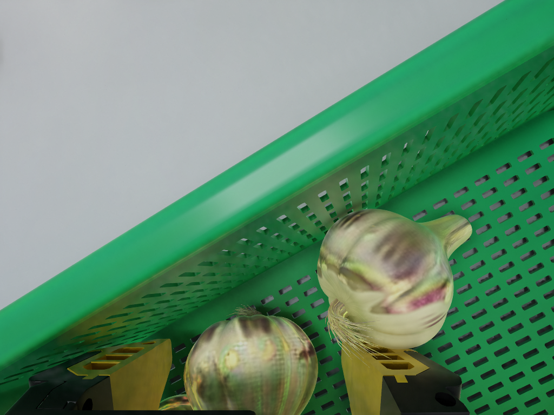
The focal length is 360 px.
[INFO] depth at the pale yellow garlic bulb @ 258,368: 146 mm
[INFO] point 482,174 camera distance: 187 mm
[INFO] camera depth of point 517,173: 185 mm
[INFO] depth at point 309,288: 200 mm
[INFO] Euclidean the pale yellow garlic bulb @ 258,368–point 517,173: 159 mm
